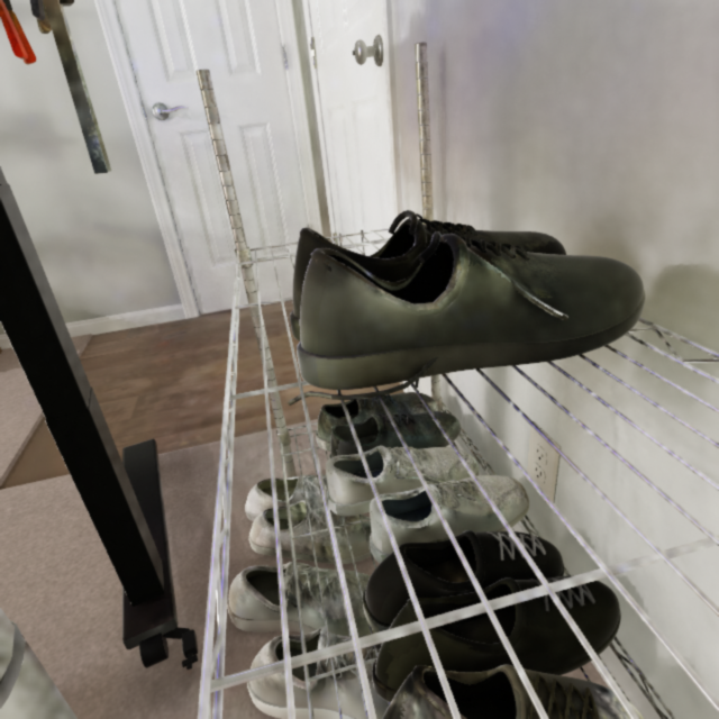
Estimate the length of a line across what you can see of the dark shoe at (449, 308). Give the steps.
Real size ≈ 29.5 cm
Opposite edges: (300, 329), (642, 281)
Size in pixels = √((642 - 300)² + (329 - 281)²) = 345 px
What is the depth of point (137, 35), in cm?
183.4
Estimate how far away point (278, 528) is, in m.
0.260
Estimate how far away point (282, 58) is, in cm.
198.4
